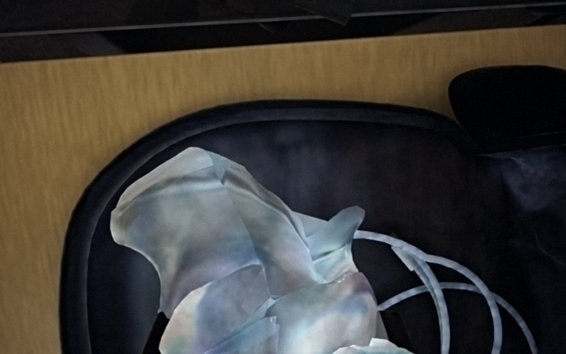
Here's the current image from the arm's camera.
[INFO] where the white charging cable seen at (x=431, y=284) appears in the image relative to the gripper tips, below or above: above
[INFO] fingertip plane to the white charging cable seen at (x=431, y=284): 10.8 cm
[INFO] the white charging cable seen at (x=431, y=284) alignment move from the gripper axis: 8.7 cm to the right and 5.0 cm down
